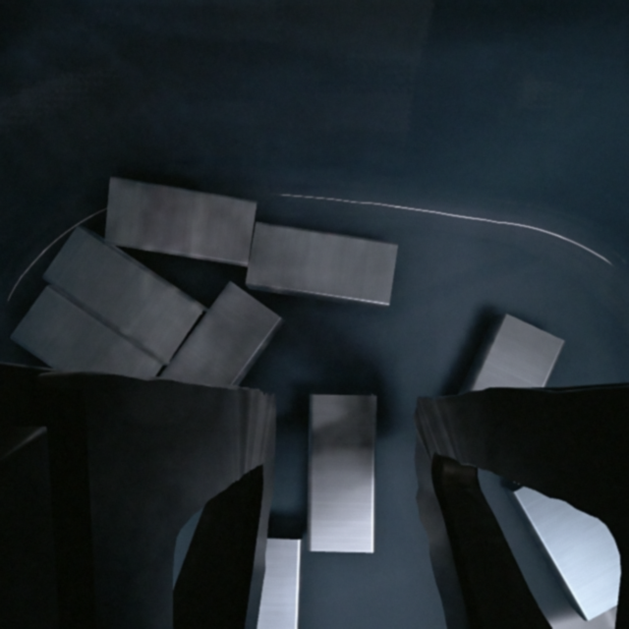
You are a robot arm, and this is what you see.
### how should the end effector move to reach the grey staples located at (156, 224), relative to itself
Left by 1.4 inches, then up by 1.5 inches, then forward by 0.6 inches.

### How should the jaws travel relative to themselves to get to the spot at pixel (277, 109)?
Left by 0.4 inches, then up by 2.2 inches, then forward by 0.3 inches.

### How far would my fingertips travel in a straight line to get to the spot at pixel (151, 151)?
Approx. 2.6 inches.

